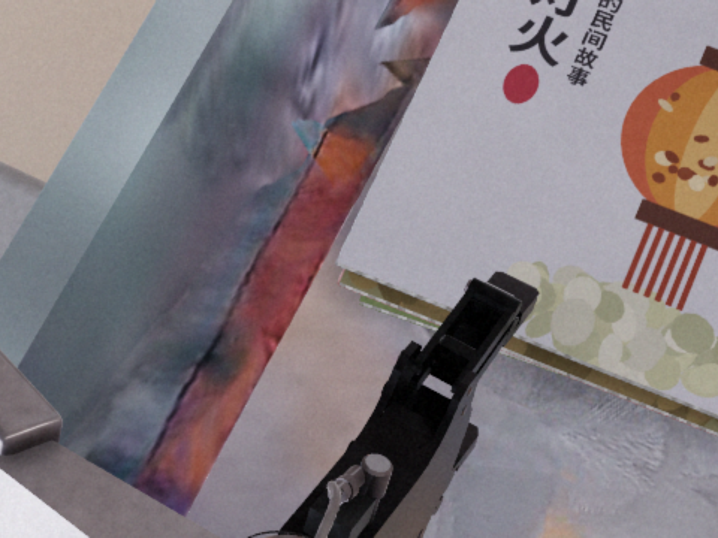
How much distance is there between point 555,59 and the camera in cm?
81.3

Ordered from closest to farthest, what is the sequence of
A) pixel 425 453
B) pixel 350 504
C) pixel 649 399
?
pixel 350 504
pixel 425 453
pixel 649 399

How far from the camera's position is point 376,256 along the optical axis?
30.87 inches

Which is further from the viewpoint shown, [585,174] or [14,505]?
[585,174]

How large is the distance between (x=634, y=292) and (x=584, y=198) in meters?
0.04

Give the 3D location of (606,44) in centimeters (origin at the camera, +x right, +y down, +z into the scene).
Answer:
(10.3, -9.4, 81.4)

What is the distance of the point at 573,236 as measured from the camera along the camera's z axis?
78.5 cm

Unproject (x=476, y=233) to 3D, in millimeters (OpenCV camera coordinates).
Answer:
(47, -14, 786)

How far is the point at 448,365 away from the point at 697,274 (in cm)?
15.7

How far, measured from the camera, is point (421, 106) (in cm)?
80.7

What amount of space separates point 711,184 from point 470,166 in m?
0.10

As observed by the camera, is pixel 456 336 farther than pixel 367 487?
Yes

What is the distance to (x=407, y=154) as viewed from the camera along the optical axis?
2.622 feet

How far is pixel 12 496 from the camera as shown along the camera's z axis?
23.91 inches

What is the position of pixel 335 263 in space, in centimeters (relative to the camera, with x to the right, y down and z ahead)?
(-0.9, -0.2, 78.7)

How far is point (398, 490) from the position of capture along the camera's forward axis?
0.63 m

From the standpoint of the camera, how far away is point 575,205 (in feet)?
2.59

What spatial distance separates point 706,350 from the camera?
76.6cm

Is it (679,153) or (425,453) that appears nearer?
(425,453)

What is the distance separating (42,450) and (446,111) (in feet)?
0.86

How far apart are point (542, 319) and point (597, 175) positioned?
0.217ft

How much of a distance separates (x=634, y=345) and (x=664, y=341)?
12 millimetres

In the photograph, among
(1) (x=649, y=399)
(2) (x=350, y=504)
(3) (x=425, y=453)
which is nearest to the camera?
(2) (x=350, y=504)
